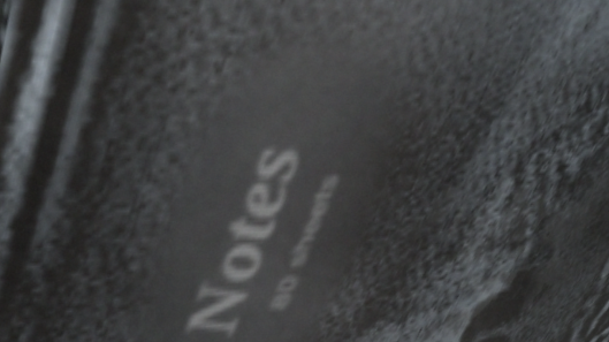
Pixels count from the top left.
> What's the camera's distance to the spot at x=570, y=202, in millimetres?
~150 mm
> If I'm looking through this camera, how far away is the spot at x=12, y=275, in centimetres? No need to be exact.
~11 cm
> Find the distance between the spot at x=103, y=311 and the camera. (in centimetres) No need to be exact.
~11 cm
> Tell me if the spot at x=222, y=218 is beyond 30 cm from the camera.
no
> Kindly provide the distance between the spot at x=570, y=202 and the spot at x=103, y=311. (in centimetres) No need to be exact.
~7 cm
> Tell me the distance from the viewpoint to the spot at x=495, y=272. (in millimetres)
~151 mm
